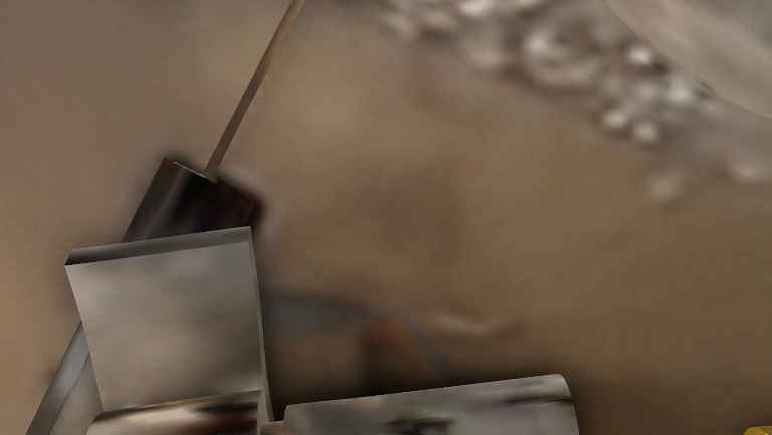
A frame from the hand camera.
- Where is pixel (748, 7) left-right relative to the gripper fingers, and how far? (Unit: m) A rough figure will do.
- 0.04 m to the right, approximately.
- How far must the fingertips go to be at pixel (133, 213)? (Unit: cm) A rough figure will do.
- 4 cm from the fingertips.
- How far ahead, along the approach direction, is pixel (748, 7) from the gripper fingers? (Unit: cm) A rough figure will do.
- Pixel (748, 7): 2 cm.
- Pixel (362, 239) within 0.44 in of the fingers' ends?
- No.
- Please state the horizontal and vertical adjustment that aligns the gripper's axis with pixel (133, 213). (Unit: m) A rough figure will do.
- Go 0.03 m to the left and 0.02 m up.
